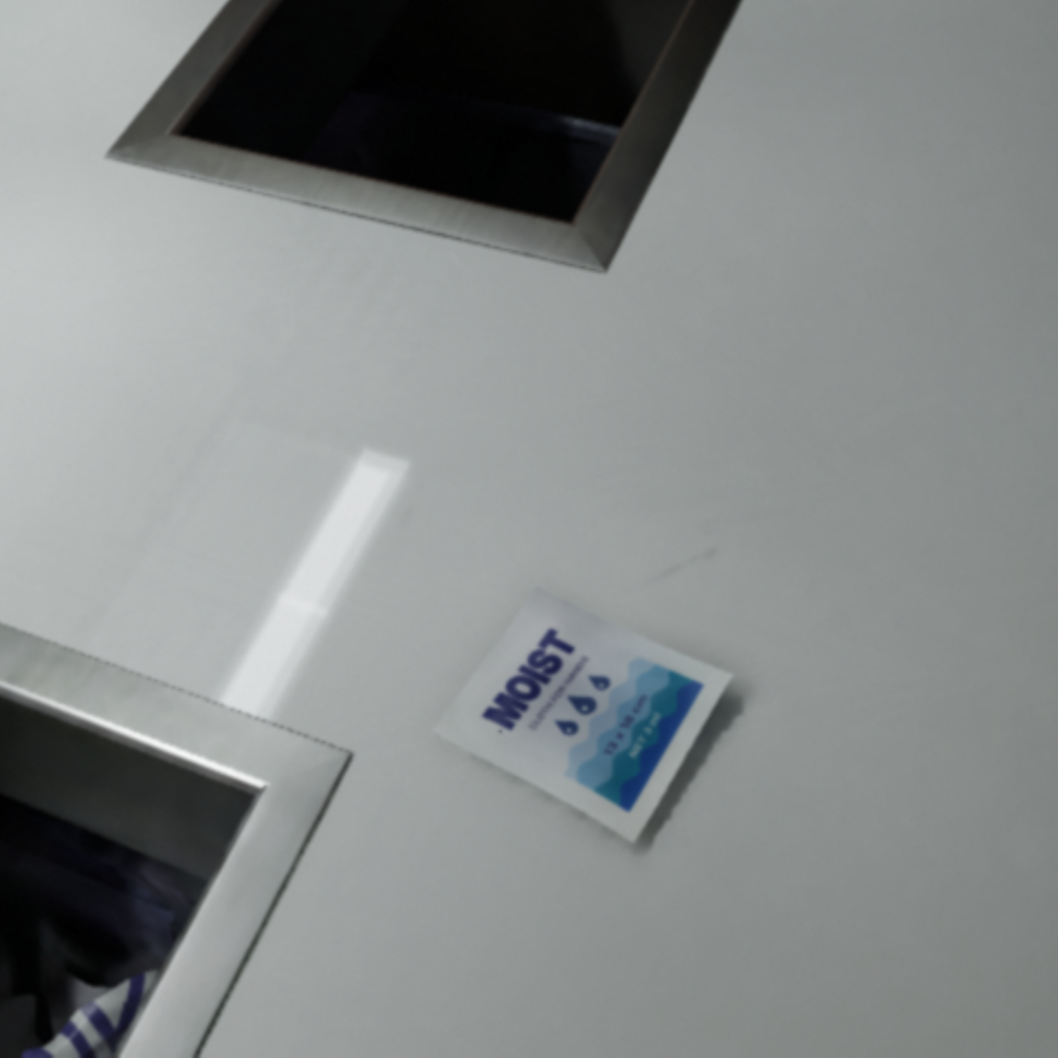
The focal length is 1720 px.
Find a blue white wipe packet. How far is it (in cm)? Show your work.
Location: (561, 671)
Endpoints: (489, 653), (683, 758)
Size in pixels = sqrt((683 - 489)**2 + (758 - 653)**2) = 221 px
Actual size ~ 5.8 cm
Distance from the camera = focal length * actual size / size in pixels = 1720 * 5.8 / 221 = 45.1 cm
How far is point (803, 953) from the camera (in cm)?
39.3
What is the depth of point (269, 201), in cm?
58.7
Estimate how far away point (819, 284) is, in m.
0.532
